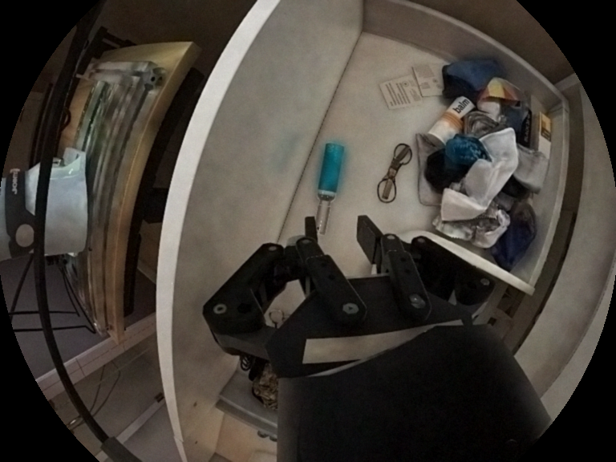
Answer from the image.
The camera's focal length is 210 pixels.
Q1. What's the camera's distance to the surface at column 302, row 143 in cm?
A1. I'd say 22.5 cm.

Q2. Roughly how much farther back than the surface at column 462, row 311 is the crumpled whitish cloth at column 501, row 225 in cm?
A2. The crumpled whitish cloth at column 501, row 225 is 10.3 cm farther back.

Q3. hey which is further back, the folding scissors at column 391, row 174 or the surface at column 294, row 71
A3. The folding scissors at column 391, row 174 sit farther back.

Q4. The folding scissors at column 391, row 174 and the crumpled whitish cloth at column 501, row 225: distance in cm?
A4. It comes to 15.0 cm.

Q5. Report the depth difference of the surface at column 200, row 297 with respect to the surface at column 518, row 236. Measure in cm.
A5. About -3.1 cm.

